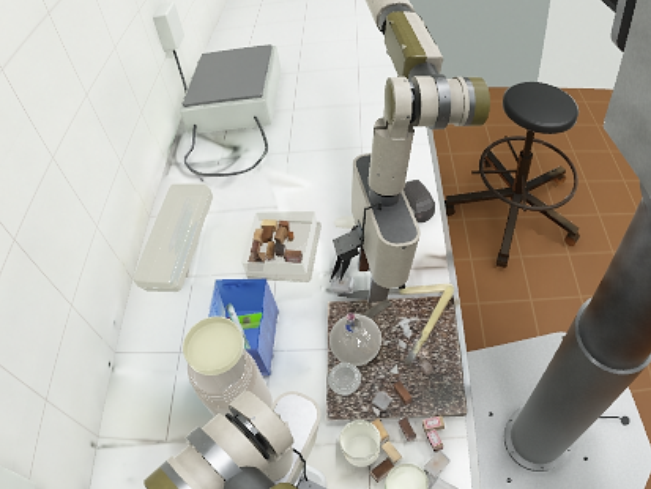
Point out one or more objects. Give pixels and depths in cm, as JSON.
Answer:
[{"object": "shallow plastic box", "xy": [303, 243], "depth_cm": 95.7}, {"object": "cream lid", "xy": [221, 349], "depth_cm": 67.5}, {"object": "off-white plastic container", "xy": [357, 434], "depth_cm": 72.0}, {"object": "translucent pencil case", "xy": [167, 248], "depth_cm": 94.1}, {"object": "laboratory stool", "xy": [558, 111], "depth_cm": 166.6}, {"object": "speckled brown stone board", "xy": [427, 395], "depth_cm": 74.0}]

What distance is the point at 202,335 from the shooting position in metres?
0.69

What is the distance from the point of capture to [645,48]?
46.5 cm

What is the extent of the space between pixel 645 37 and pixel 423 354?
21.44 inches

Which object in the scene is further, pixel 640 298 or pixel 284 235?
pixel 284 235

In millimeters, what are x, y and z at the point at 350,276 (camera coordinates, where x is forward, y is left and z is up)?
(886, -43, -55)

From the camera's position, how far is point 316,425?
1.572ft

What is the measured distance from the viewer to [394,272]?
594mm

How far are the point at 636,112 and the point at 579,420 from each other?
0.65 metres

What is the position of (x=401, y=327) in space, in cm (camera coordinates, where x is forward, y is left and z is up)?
(81.7, -12.0, -13.1)

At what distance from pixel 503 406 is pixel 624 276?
776 mm

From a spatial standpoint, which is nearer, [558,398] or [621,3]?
[621,3]

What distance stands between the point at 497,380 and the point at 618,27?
1046mm

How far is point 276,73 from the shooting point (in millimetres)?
1273

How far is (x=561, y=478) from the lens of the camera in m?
1.14

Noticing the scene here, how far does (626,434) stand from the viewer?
1180mm

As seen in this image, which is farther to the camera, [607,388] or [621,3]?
[607,388]

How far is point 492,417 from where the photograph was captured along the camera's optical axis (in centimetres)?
127.6
